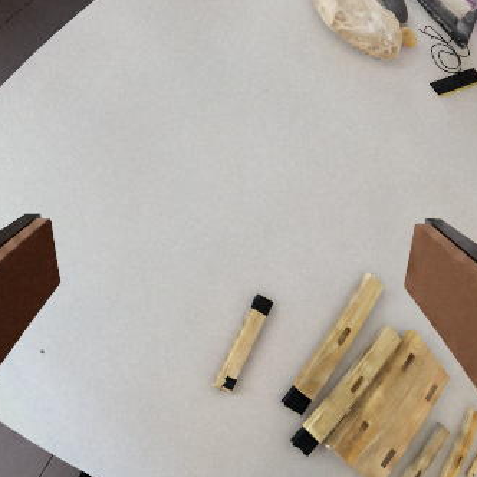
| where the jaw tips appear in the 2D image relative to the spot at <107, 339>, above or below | Above. |
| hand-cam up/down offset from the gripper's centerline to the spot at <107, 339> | Down 25.3 centimeters. |
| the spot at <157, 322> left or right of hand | Left. |
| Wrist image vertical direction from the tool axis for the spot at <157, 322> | Down. |
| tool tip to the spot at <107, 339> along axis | 32.4 centimeters. |
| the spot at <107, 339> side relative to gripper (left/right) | Left. |
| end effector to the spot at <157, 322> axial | 35.4 centimeters. |
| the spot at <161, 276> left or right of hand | Left. |
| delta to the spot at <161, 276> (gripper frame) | Left 9.1 centimeters, down 19.7 centimeters and forward 38.4 centimeters. |
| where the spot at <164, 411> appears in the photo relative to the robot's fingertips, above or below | Below. |
